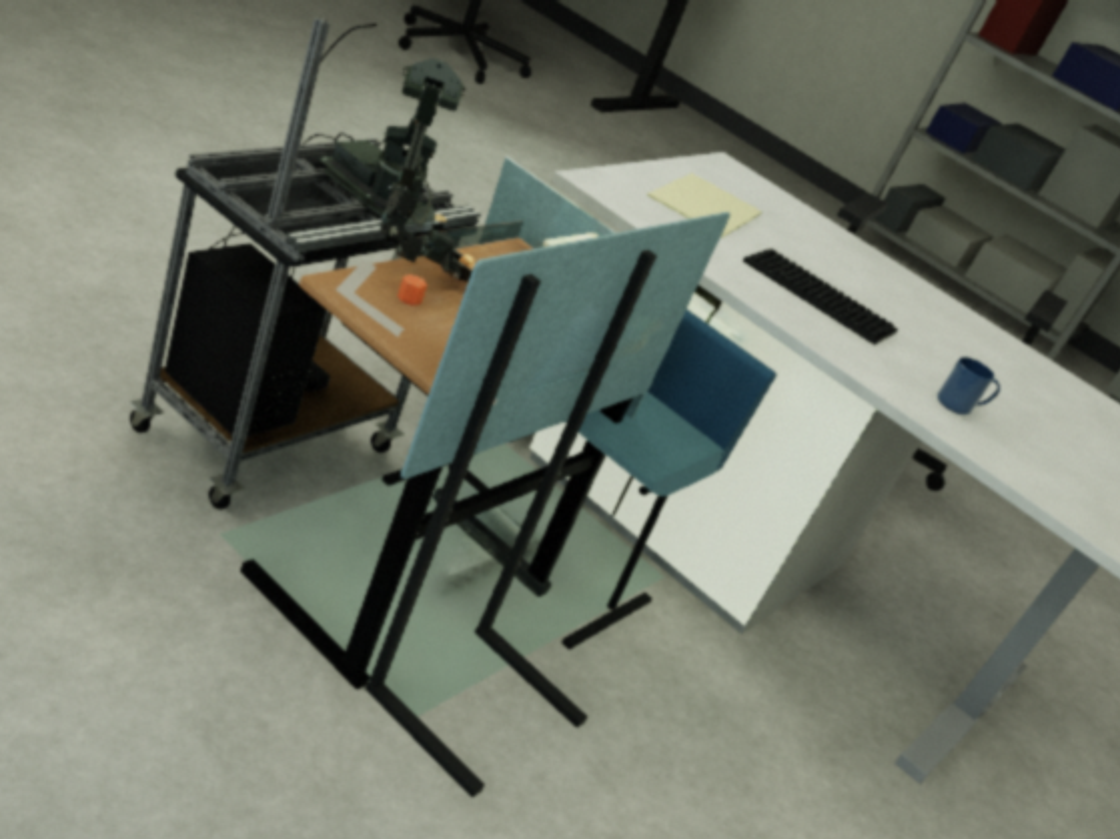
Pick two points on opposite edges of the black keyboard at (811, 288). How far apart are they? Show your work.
Actual span ≈ 36.0 cm
Edge pixels: (755, 253), (889, 338)
Span in the image = √((889 - 755)² + (338 - 253)²) = 159 px
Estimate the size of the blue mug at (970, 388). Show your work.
Actual span ≈ 12.0 cm
Edge pixels: (955, 412), (985, 365)
Span in the image = √((985 - 955)² + (412 - 365)²) = 56 px
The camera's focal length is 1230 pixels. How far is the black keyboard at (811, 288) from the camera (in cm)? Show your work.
Distance from the camera = focal length · actual span / span in the image = 1230 · 36.0 / 159 = 278.5 cm
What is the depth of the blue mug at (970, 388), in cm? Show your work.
Distance from the camera = focal length · actual span / span in the image = 1230 · 12.0 / 56 = 263.6 cm
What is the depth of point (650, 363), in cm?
241.6
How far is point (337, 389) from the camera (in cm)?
284.0
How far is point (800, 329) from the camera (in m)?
2.608
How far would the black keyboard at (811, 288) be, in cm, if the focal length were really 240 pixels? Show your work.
Distance from the camera = focal length · actual span / span in the image = 240 · 36.0 / 159 = 54.3 cm
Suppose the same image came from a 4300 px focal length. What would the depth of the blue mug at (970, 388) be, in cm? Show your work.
Distance from the camera = focal length · actual span / span in the image = 4300 · 12.0 / 56 = 921.4 cm
